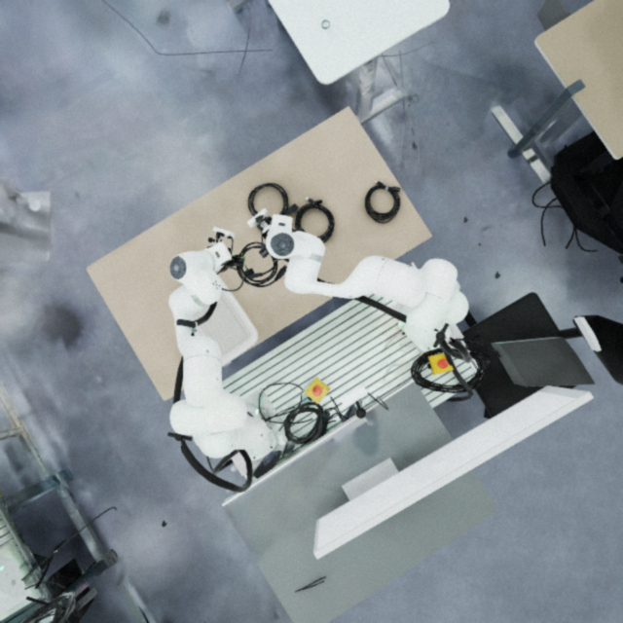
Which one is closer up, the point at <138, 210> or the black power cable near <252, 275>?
The black power cable near <252, 275>.
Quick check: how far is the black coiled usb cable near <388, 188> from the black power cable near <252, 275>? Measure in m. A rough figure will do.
0.6 m.
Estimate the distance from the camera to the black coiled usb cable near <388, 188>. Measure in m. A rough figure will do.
2.3 m.
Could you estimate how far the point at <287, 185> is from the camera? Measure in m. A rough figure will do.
2.3 m.
